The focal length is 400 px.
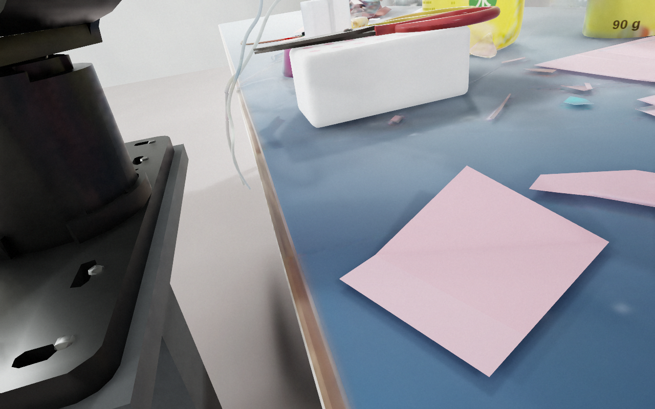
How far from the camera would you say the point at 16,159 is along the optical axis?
135 mm

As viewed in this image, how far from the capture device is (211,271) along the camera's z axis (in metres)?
1.41

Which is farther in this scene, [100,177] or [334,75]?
[334,75]

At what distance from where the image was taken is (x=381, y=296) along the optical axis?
126mm

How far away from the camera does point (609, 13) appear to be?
1.365 ft

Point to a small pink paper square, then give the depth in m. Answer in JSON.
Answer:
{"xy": [509, 271], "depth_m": 0.128}

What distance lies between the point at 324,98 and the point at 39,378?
9.14 inches

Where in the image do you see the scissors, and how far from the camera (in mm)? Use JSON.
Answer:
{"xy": [449, 21], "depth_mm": 291}

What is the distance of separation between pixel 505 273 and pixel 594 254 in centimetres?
3.1

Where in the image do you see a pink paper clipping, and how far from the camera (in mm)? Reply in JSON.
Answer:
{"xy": [605, 184], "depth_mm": 165}

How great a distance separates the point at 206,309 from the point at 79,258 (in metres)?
1.17

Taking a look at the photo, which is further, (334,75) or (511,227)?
(334,75)

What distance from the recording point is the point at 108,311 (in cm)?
11.3

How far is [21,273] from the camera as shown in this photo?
0.14 m

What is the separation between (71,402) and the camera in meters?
0.10

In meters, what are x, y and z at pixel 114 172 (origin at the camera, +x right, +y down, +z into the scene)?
(-0.086, -0.013, 0.161)

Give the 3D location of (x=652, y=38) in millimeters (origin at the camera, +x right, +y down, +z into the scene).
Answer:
(319, -163, 389)

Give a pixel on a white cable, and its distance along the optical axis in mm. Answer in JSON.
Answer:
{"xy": [229, 109], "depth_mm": 469}

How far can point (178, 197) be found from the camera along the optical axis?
0.22 metres

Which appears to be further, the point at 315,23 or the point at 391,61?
the point at 315,23

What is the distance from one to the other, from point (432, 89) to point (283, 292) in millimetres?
1045
